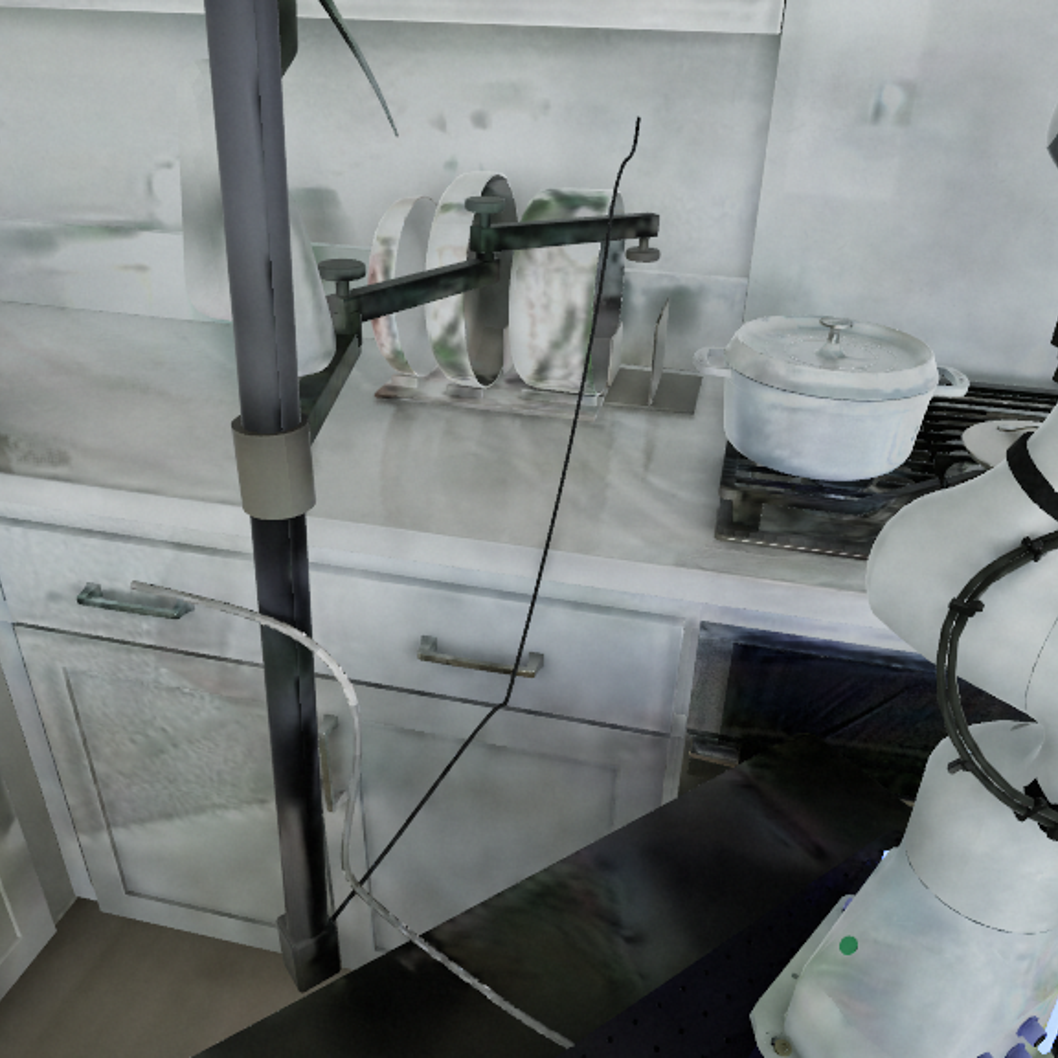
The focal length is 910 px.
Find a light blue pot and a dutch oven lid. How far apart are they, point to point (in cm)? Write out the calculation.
Light blue pot: at (792, 436), depth ≈ 100.6 cm
Dutch oven lid: at (856, 360), depth ≈ 104.4 cm
Gap in the image plane ≈ 12.3 cm
Depth gap = 104.4 - 100.6 = 3.8 cm
Distance = √(gap in the image plane² + depth gap²) = √(12.3² + 3.8²) = 12.9 cm
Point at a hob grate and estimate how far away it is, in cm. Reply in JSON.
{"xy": [746, 507], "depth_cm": 101.5}
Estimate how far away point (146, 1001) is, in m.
1.507
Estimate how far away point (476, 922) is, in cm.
79.6
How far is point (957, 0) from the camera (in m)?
1.192
